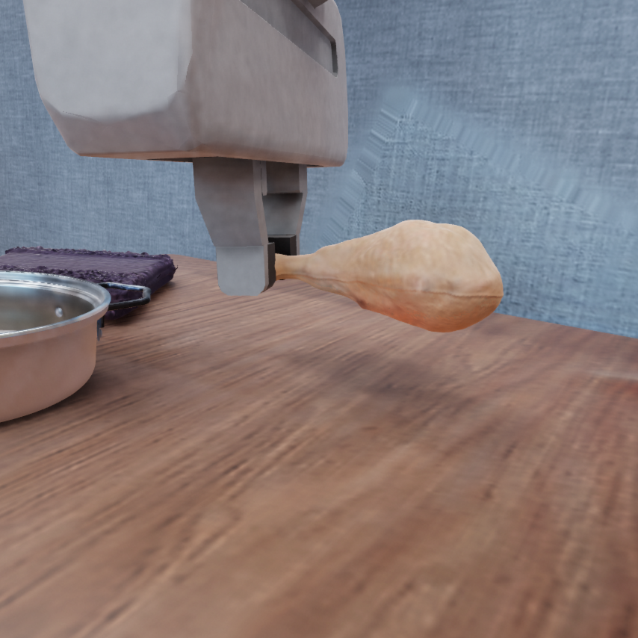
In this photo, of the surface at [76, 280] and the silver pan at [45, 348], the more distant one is the surface at [76, 280].
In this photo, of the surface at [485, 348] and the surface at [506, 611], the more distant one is the surface at [485, 348].
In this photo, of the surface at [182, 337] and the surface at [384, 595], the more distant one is the surface at [182, 337].
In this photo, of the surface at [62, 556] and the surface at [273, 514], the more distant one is the surface at [273, 514].
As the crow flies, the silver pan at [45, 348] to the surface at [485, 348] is 199 millimeters.
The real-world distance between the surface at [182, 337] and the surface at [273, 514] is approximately 149 millimeters.
